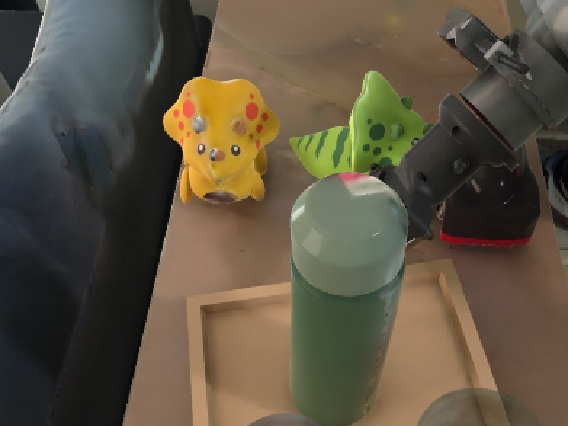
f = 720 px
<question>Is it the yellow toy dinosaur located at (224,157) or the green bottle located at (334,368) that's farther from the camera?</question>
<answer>yellow toy dinosaur</answer>
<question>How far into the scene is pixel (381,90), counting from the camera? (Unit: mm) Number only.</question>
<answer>653</answer>
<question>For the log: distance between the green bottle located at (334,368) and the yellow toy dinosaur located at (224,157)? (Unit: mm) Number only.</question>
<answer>259</answer>
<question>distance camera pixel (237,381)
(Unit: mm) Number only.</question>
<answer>552</answer>
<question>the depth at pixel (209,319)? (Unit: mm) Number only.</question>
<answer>592</answer>
